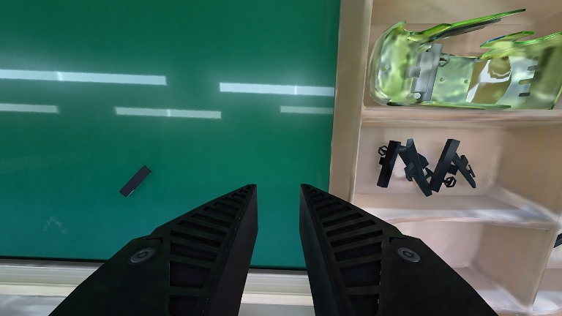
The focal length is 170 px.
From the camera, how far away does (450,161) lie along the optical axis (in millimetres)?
143

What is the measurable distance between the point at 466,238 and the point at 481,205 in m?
0.051

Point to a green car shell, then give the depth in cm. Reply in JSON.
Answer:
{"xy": [527, 64], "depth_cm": 13.3}

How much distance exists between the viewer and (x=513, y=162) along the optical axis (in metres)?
0.147

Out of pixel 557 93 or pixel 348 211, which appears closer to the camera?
pixel 348 211

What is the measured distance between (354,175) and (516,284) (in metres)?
0.178

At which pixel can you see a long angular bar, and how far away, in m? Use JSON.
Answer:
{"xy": [436, 183], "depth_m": 0.147}

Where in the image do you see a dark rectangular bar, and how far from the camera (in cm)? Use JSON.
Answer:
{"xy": [144, 172], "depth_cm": 16.9}

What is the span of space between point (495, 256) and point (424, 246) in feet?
0.674

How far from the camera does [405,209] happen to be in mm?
141

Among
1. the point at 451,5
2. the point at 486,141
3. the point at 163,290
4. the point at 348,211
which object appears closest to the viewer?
the point at 163,290

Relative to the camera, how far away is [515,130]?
0.473 ft

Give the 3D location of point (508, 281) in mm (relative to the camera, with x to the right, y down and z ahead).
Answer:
(198, 107, 151)

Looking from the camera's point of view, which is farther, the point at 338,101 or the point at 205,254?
the point at 338,101

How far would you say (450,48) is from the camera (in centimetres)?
14.1

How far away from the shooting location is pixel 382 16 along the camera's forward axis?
128 millimetres

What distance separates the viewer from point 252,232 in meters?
0.078

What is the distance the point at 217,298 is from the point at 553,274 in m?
0.325

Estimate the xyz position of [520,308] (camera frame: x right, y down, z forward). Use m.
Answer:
(0.197, 0.124, 0.143)

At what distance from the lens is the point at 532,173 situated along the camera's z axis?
0.449ft
